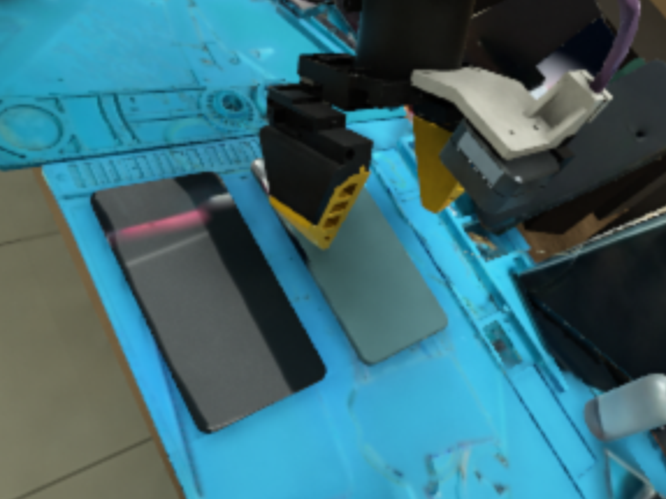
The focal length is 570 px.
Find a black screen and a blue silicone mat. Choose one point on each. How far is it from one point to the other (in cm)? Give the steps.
Black screen: at (221, 298), depth ≈ 32.1 cm
Blue silicone mat: at (165, 398), depth ≈ 28.4 cm
Difference in the image plane ≈ 5.2 cm
Depth difference = 32.1 - 28.4 = 3.7 cm
Straight-line distance = √(difference in the image plane² + depth difference²) = √(5.2² + 3.7²) = 6.4 cm
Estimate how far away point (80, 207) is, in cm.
31.4
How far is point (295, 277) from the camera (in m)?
0.356
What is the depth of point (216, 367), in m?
0.300
